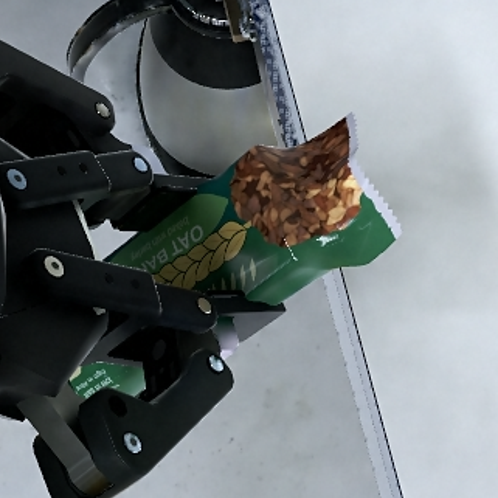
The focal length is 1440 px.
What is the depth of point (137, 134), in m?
1.211
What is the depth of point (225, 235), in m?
0.421
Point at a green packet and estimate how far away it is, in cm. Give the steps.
Pixel: (262, 205)
Edges: (221, 172), (280, 302)
Size in pixels = √((280 - 221)² + (302 - 172)²) = 143 px
Physical size ≈ 4.2 cm
Distance from the camera = focal length · physical size / size in pixels = 1440 · 4.2 / 143 = 42.3 cm
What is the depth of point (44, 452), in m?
0.357
